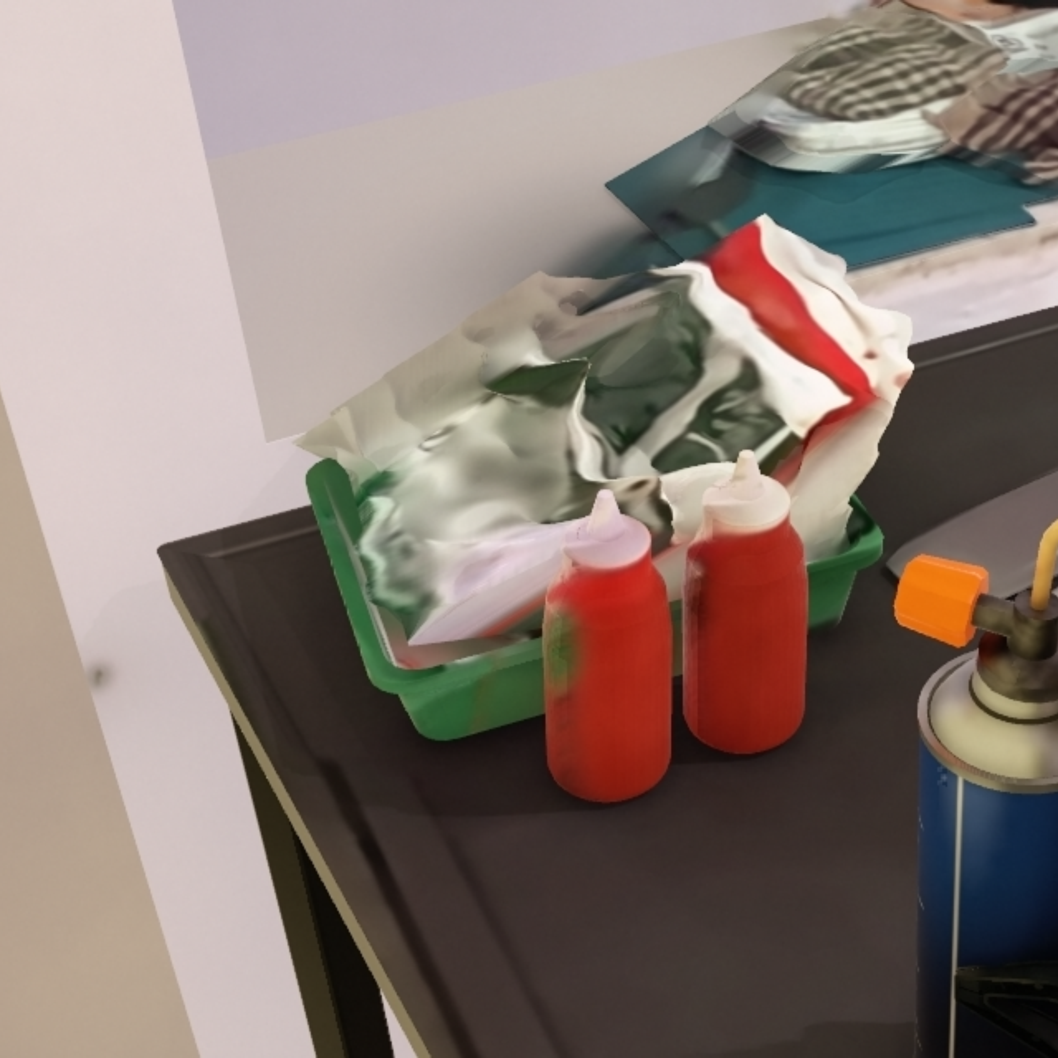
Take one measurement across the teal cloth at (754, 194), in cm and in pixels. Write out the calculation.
Real size: about 26.2 cm
Endpoints: (608, 189), (1026, 206)
Size in pixels = sqrt((1026 - 608)^2 + (206 - 189)^2) = 418 px
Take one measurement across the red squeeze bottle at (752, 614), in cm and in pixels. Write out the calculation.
Real size: about 5.4 cm
Endpoints: (682, 614), (807, 614)
Size in pixels = 807 - 682 = 125 px
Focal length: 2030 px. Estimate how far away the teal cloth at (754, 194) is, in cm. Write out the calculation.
Distance = focal length * real size / size in pixels = 2030 * 26.2 / 418 = 127.2 cm
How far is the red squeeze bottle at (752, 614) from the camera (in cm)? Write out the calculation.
Distance = focal length * real size / size in pixels = 2030 * 5.4 / 125 = 87.7 cm
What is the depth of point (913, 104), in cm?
128.1
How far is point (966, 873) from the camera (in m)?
0.655
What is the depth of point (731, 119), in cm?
132.0
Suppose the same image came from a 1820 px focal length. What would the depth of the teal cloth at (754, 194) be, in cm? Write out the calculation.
Distance = focal length * real size / size in pixels = 1820 * 26.2 / 418 = 114.1 cm
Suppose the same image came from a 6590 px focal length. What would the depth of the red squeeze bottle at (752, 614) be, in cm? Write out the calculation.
Distance = focal length * real size / size in pixels = 6590 * 5.4 / 125 = 284.7 cm
